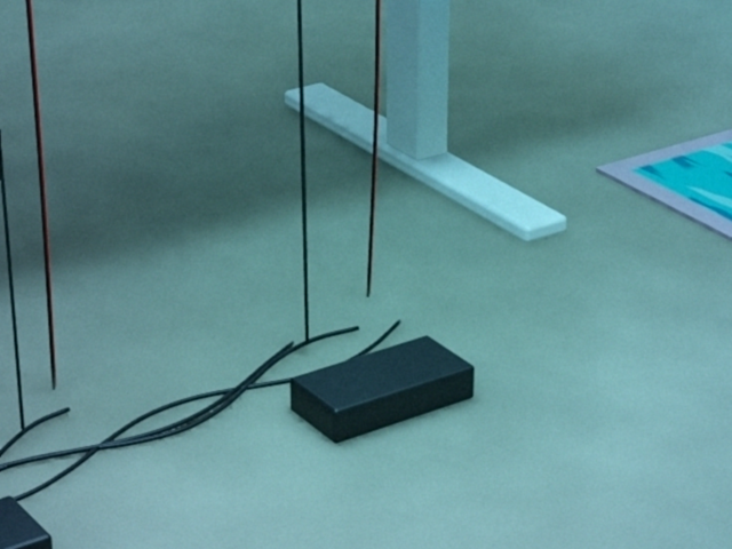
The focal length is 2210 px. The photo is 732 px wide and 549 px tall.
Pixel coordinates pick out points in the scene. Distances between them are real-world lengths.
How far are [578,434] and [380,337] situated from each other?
355 millimetres

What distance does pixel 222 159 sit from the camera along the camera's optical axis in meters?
3.62

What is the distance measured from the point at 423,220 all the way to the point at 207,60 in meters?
0.80

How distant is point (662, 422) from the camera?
9.303ft

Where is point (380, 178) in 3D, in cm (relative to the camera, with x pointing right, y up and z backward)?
(2.3, 15.3, -354.5)

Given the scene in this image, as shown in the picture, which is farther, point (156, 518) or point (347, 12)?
point (347, 12)

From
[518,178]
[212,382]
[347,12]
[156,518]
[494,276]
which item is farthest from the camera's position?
[347,12]

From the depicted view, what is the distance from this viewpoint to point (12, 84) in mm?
3928

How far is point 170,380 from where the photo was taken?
2.94 meters

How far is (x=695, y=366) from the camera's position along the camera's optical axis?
2.97m

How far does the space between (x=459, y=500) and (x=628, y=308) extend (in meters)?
0.58

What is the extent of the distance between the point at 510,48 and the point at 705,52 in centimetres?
35.8

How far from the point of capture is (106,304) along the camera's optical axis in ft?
10.30

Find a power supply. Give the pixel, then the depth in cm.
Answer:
[327, 405], 277.6 cm

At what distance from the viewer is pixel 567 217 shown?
3.41 meters

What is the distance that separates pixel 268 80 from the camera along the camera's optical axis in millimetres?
3943

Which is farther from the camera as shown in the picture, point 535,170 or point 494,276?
point 535,170

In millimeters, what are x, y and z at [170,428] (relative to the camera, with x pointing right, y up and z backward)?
(-248, -196, -2809)
